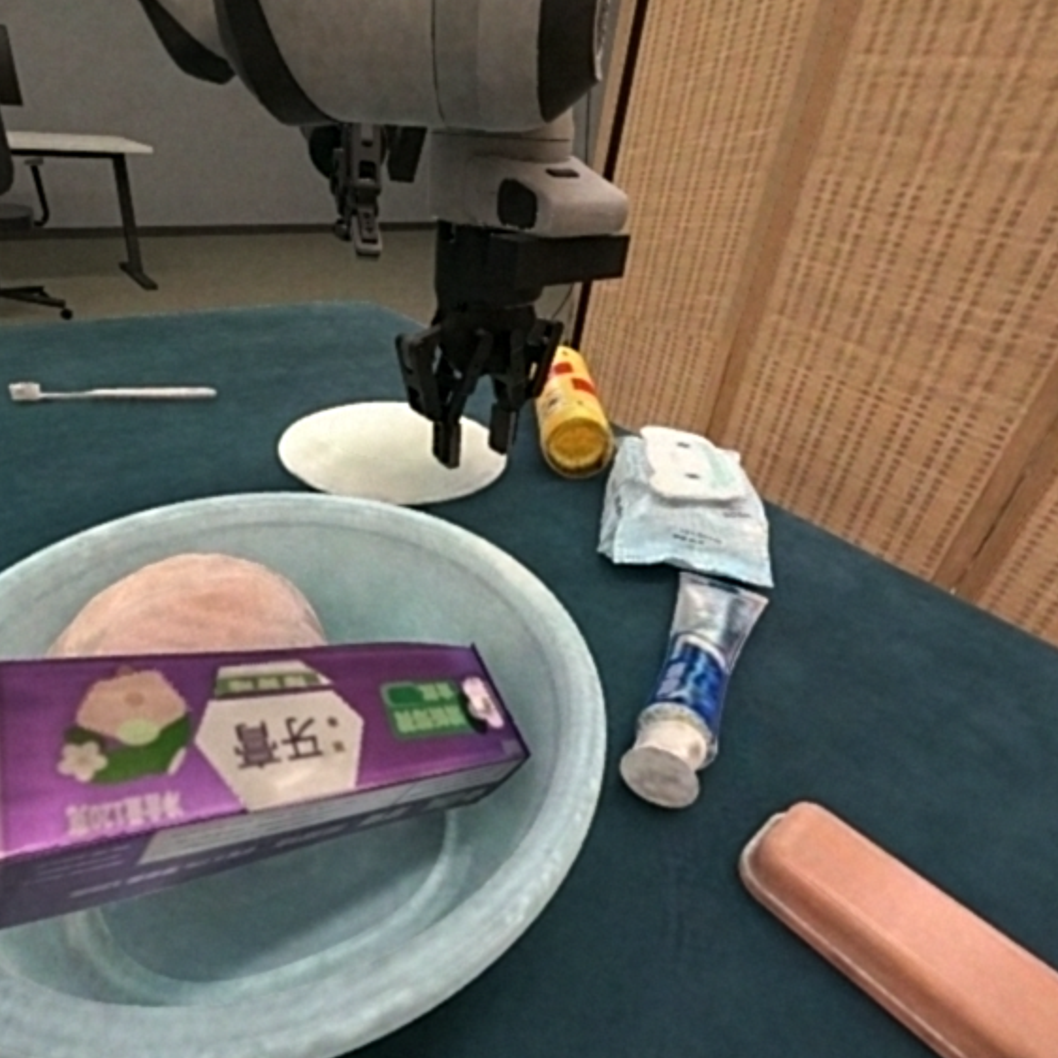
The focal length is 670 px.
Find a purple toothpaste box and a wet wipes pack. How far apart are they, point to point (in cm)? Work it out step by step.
Purple toothpaste box: at (147, 784), depth ≈ 18.1 cm
Wet wipes pack: at (695, 524), depth ≈ 46.2 cm
Offset in the image plane ≈ 26.5 cm
Depth offset = 46.2 − 18.1 = 28.1 cm
Total distance = √(offset in the image plane² + depth offset²) = √(26.5² + 28.1²) = 38.6 cm
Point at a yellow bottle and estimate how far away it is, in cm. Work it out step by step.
Location: (567, 422)
Edge pixels: (538, 425), (598, 401)
Apparent span = √((598 − 538)² + (425 − 401)²) = 65 px
Real span ≈ 5.7 cm
Depth = focal length × real span / apparent span = 670 × 5.7 / 65 = 58.8 cm
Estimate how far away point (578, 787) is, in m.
0.215
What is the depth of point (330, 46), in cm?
29.3
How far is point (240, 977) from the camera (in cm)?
23.5
